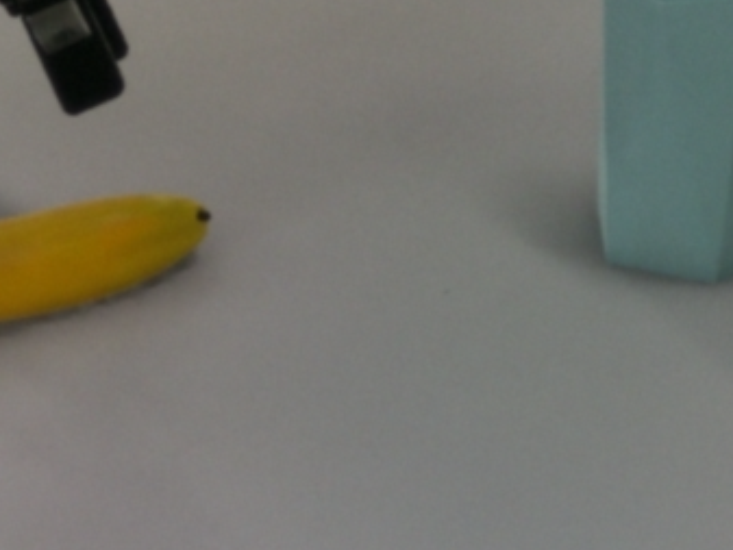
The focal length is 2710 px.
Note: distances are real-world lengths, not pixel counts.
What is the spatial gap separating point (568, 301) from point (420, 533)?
149 mm

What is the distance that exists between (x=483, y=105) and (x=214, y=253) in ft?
0.501

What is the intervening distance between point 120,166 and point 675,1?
266mm

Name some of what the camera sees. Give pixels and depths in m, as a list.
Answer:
- light blue mug (662, 120): 0.948 m

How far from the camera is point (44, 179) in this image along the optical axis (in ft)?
3.562

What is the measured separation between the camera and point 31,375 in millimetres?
953

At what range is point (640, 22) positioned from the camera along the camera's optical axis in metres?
0.940

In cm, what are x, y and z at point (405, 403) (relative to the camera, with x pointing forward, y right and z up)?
(91.6, 1.3, -4.3)

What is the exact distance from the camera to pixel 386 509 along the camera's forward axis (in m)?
0.861

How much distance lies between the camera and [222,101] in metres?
1.136

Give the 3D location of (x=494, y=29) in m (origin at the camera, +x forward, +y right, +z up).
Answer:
(1.177, 0.056, 0.107)

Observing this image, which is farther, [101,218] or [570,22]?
[570,22]

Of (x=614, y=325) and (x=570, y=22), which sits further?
(x=570, y=22)

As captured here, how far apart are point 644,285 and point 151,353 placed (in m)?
0.178

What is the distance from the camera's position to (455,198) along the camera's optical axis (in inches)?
41.02

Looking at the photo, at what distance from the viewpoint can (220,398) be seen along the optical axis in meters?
0.928

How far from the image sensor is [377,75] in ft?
3.759
